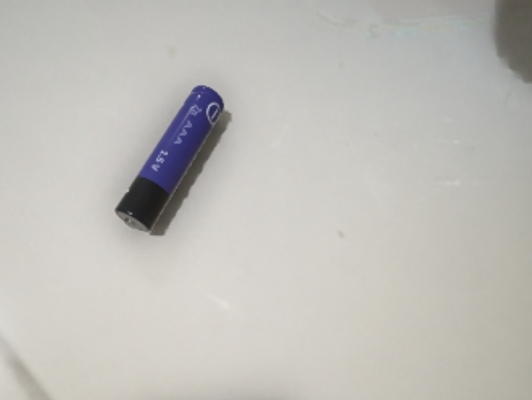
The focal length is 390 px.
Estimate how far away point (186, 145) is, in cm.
10.1
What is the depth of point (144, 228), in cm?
9.9
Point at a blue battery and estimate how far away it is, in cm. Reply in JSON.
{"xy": [142, 207], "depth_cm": 9.4}
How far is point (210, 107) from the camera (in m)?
0.105
